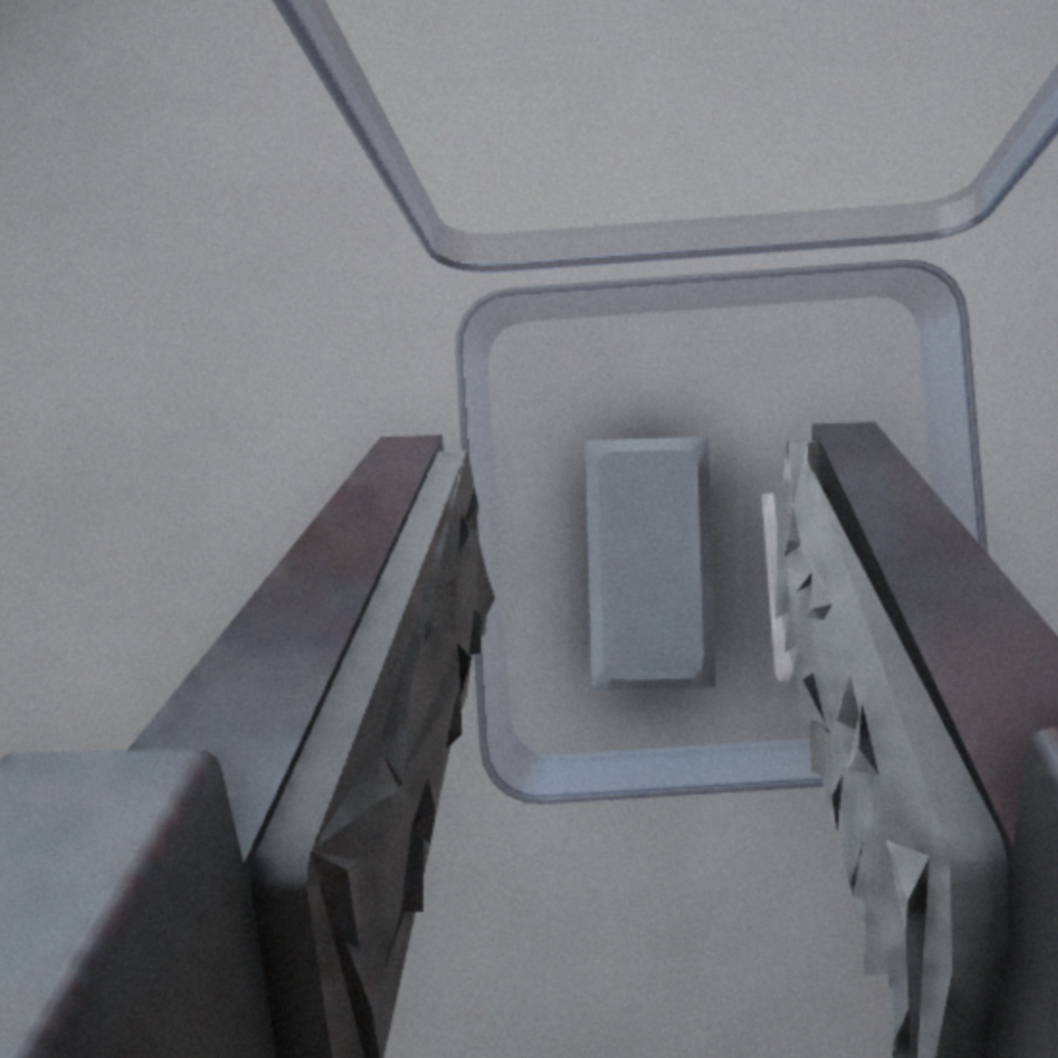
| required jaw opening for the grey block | 1.4cm |
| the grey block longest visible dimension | 2.8cm |
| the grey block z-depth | 11.3cm |
